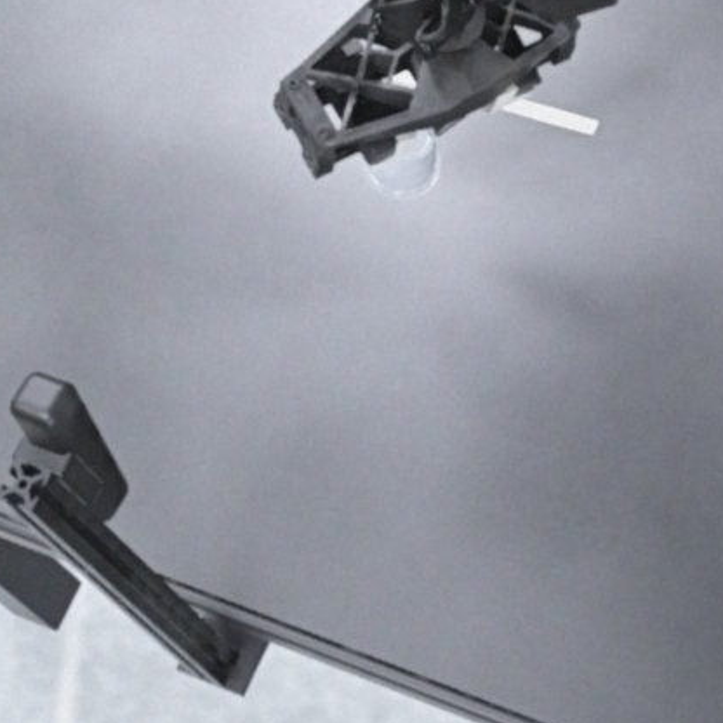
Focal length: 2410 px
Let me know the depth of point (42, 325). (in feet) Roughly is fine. Around 4 feet.
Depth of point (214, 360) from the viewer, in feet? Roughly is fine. About 4 feet from the camera.
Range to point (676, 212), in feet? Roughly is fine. The depth is 4 feet.
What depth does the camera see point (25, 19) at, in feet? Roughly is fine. That's 5 feet.
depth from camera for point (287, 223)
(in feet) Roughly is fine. Depth: 4 feet.
